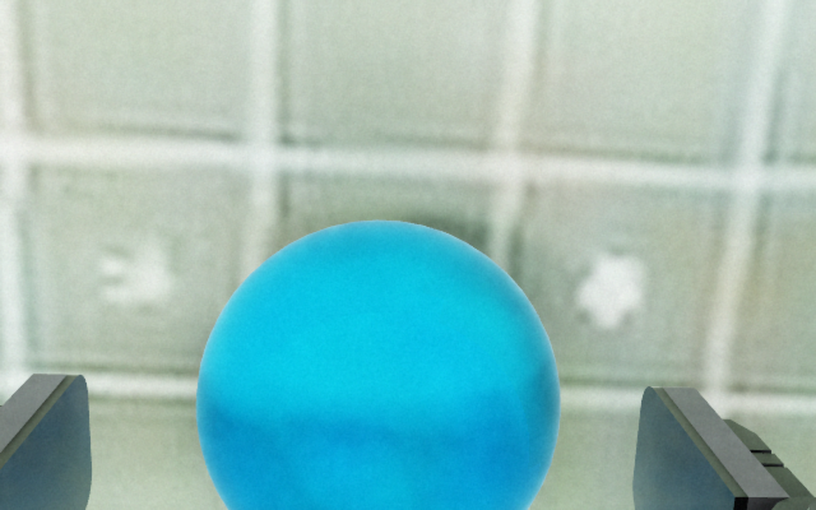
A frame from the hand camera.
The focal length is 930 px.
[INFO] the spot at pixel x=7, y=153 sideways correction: left: 3 inches
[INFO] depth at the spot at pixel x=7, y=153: 7 inches
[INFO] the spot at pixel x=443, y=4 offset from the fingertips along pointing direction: 2 inches
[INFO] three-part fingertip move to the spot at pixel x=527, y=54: right: 1 inch; up: 2 inches; forward: 2 inches
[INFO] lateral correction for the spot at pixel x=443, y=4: right
